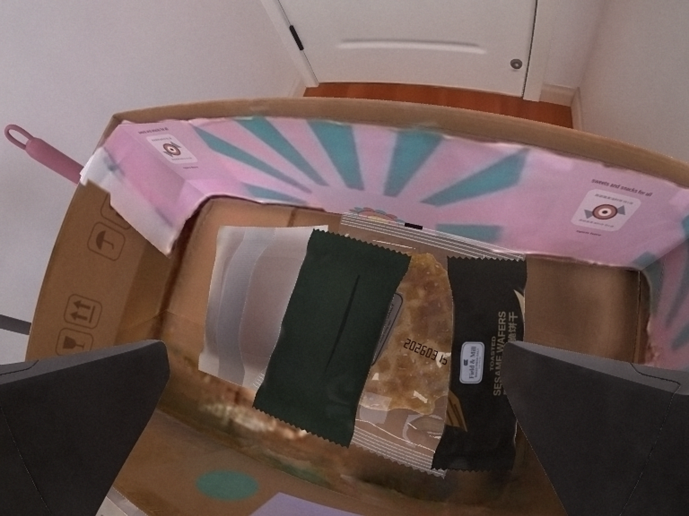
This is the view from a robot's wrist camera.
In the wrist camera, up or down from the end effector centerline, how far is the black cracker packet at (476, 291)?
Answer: Up 0.1 inches
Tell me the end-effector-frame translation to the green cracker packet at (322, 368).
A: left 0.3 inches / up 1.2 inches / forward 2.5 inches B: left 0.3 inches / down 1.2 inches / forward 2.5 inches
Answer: B
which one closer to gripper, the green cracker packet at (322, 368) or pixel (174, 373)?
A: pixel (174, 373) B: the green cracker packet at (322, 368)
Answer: B
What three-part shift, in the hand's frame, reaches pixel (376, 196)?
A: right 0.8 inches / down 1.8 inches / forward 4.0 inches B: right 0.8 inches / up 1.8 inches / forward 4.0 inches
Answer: B
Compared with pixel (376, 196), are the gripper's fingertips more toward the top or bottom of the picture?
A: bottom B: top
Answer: A
